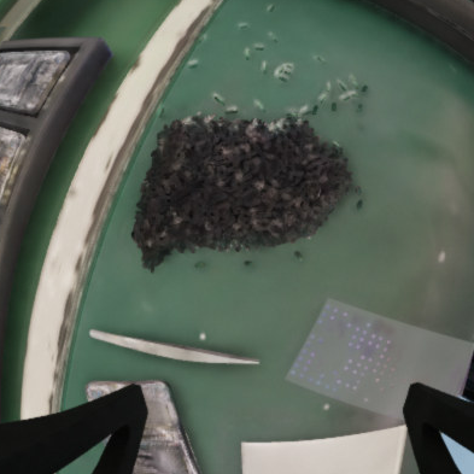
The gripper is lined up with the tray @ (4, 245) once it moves 23.7 centimeters left and 1.9 centimeters up.
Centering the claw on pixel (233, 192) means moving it 2.7 centimeters left and 6.2 centimeters up.
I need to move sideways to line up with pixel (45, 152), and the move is 21.0 centimeters left.
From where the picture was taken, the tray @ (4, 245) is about 18.0 centimeters away.
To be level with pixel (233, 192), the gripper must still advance 12.6 centimeters.
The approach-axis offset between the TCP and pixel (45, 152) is 14.3 centimeters.
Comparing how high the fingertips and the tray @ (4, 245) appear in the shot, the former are lower.
